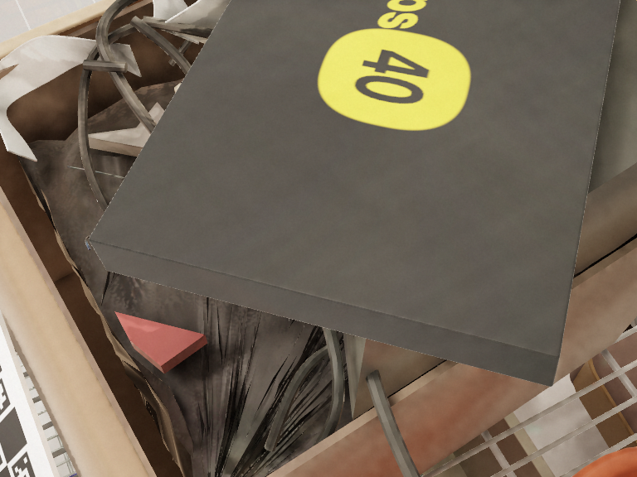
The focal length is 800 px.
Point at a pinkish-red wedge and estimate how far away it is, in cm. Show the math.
Position in the image: (167, 355)
Edges: (151, 363), (161, 323)
Size in pixels = sqrt((161 - 151)**2 + (363 - 323)**2) = 41 px
True size ~ 1.8 cm
Distance = focal length * true size / size in pixels = 800 * 1.8 / 41 = 35.1 cm
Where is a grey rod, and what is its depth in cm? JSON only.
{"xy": [396, 441], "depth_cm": 31.1}
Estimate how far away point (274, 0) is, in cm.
36.0
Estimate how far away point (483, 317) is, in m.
0.249
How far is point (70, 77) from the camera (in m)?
0.432
